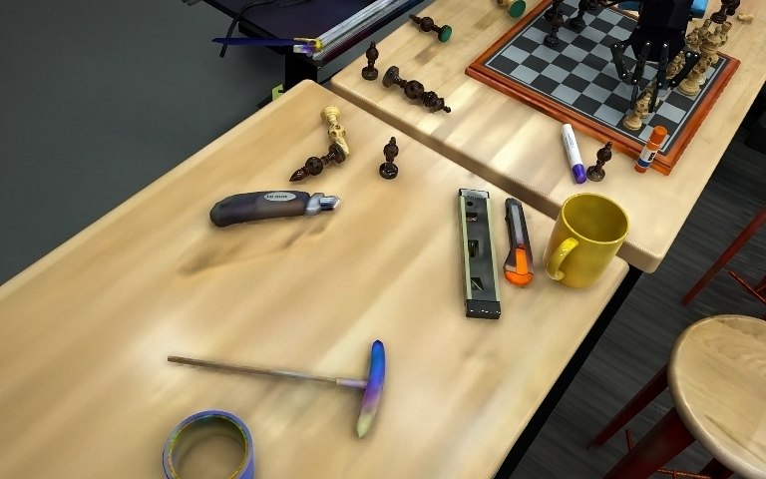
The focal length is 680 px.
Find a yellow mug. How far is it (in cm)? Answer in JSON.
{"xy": [573, 263], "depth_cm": 86.8}
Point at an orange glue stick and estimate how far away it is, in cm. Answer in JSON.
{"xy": [648, 157], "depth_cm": 104.0}
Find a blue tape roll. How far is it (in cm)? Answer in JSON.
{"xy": [203, 427], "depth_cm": 71.2}
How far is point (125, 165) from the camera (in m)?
2.27
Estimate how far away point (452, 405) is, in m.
0.78
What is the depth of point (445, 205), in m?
0.98
